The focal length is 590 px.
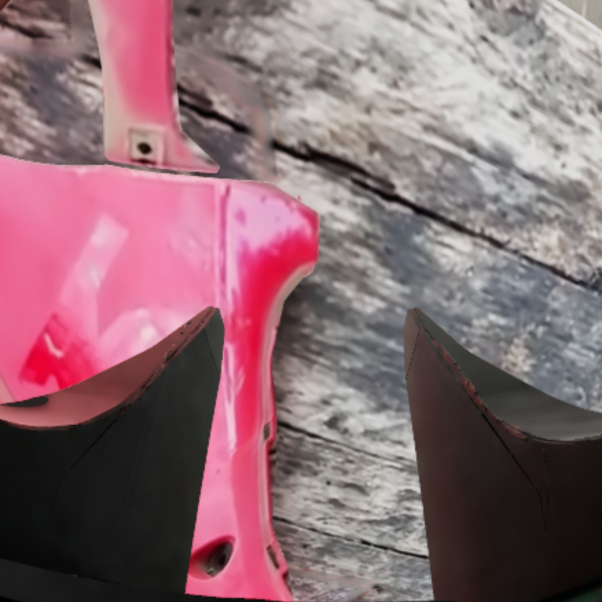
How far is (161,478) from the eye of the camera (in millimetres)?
103

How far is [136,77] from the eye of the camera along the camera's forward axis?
19.4 cm

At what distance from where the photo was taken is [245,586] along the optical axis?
0.317 m

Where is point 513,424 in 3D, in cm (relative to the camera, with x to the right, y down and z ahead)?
(2.7, 1.7, 7.3)

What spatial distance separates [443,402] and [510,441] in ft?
0.118

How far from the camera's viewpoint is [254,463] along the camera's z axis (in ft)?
0.986

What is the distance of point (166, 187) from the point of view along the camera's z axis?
22.3cm

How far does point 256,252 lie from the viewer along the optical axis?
0.241m

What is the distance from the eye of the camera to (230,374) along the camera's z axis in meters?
0.258

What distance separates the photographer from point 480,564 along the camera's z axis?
82 mm

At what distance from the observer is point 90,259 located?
233mm

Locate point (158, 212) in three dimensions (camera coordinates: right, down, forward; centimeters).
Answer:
(-5.7, -3.4, 22.7)

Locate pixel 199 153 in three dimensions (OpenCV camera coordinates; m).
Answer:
(-0.039, -0.056, 0.217)

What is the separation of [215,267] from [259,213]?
0.095ft
